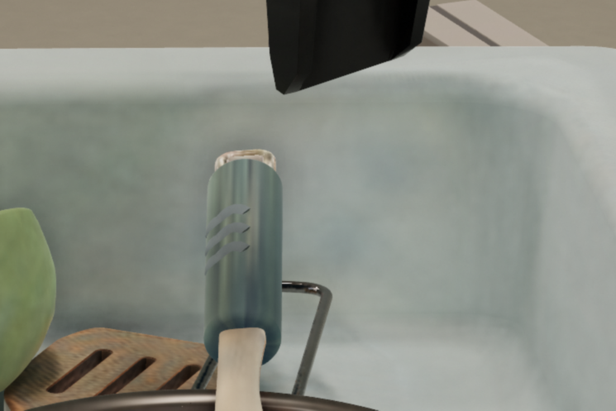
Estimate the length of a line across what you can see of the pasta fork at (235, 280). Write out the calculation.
Physical span: about 1.4 cm
Edges: (205, 280), (281, 280)
Apparent span = 281 - 205 = 76 px
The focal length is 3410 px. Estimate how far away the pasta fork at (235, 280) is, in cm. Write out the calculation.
Depth = focal length * physical span / apparent span = 3410 * 1.4 / 76 = 62.8 cm
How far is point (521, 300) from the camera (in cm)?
71.2
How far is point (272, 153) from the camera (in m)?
0.710
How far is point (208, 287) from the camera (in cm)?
64.0
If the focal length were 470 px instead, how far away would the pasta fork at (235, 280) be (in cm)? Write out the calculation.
Depth = focal length * physical span / apparent span = 470 * 1.4 / 76 = 8.7 cm
